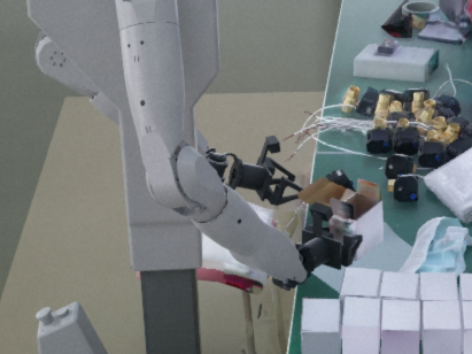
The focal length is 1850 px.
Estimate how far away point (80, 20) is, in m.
3.77
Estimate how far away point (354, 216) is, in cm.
397.1
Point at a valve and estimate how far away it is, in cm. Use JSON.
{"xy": [455, 107], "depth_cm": 468.4}
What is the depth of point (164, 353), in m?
4.18
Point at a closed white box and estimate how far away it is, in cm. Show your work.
Location: (326, 318)
Endpoints: (300, 332), (340, 332)
Size in pixels = 340 − 300 = 40 px
Actual size ≈ 7.9 cm
Depth = focal length × actual size ÷ size in pixels = 1850 × 7.9 ÷ 40 = 365.4 cm
